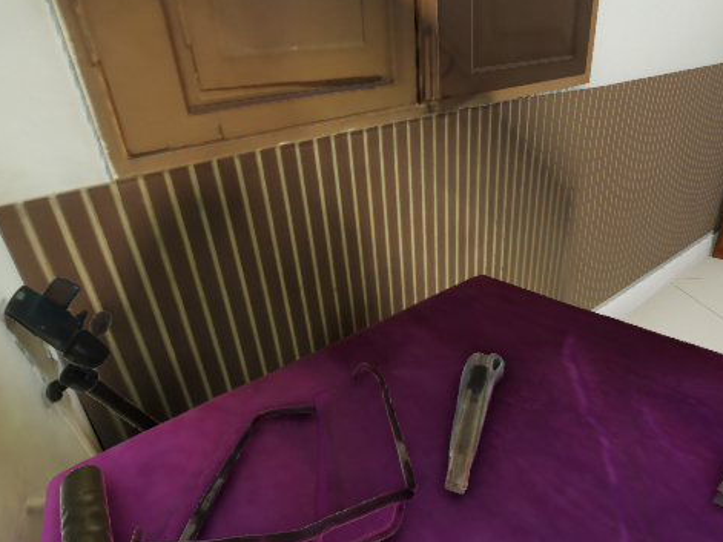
The distance from the camera to the surface at (261, 129) is 563 mm.
For the black tripod at pixel (60, 329) versus the utility knife at pixel (478, 370), closer to the camera is the utility knife.
The surface at (194, 76) lies at roughly 490 mm from the camera.
Between the surface at (613, 396) and the surface at (304, 453), the one closer to the camera is the surface at (304, 453).
Along the camera's viewing axis, the surface at (221, 485) is 217 mm out.
